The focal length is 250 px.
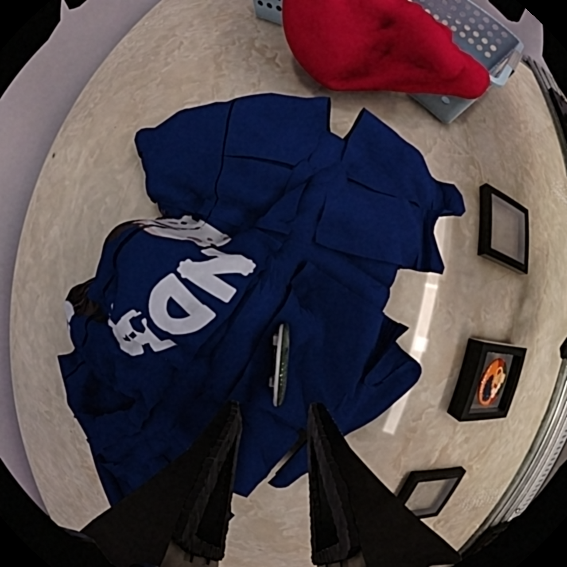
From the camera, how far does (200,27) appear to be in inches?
7.42

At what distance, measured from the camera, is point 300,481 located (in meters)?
0.173

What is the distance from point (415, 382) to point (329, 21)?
260mm

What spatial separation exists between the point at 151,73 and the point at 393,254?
1.012 ft

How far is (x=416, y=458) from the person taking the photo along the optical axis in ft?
0.564

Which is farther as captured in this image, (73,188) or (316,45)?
(73,188)

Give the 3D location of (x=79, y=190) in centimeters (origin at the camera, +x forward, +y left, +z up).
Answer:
(18.3, 20.5, 9.4)

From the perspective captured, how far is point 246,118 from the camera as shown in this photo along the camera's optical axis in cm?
13.2

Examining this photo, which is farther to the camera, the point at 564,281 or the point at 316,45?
the point at 564,281

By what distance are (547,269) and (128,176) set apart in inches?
17.65

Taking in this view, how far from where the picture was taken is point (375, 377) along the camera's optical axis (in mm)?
138

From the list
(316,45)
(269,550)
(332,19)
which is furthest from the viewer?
(269,550)

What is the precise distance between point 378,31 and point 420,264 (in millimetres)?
163

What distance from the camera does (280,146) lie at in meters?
0.135

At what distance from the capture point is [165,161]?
0.481ft

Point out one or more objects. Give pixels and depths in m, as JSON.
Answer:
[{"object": "oval disc", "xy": [494, 370], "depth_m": 0.153}, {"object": "red garment", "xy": [409, 59], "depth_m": 0.099}]

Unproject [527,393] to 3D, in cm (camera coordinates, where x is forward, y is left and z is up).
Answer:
(17.1, -27.8, -12.5)

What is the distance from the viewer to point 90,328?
0.112 meters
